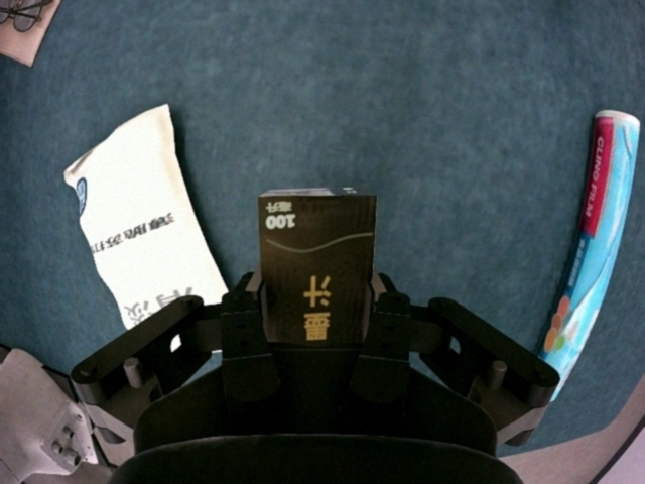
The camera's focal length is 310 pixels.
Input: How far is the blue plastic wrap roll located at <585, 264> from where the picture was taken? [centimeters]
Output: approximately 21.4cm
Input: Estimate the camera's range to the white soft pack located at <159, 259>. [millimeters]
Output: approximately 204mm
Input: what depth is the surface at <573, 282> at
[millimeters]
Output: approximately 225mm
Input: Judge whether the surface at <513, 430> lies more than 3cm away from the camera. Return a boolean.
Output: true
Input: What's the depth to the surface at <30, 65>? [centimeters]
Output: approximately 17.3cm
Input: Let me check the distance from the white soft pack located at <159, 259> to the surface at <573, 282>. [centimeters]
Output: approximately 35.2cm
